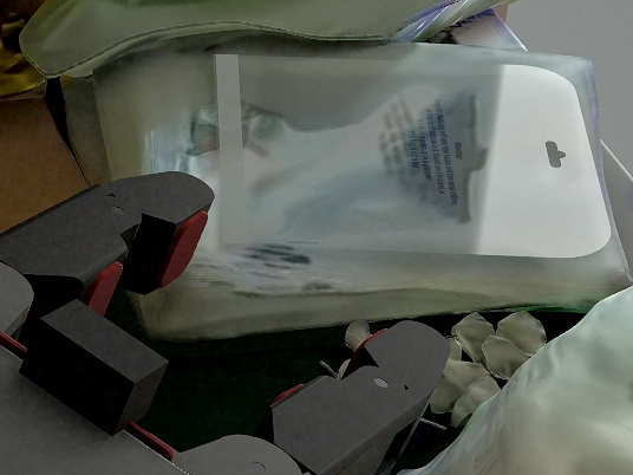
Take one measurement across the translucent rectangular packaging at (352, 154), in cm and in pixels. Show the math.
Actual size ≈ 19.0 cm
Edge pixels: (217, 150), (593, 163)
Size in the image = √((593 − 217)² + (163 − 150)²) = 376 px
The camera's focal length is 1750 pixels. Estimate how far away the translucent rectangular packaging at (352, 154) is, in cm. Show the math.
Depth = focal length × actual size ÷ size in the image = 1750 × 19.0 ÷ 376 = 88.4 cm
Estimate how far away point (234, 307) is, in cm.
80.7
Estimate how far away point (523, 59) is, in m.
0.975
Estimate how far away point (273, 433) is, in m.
0.629
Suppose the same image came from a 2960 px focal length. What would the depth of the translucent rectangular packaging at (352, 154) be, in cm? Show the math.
Depth = focal length × actual size ÷ size in the image = 2960 × 19.0 ÷ 376 = 149.6 cm
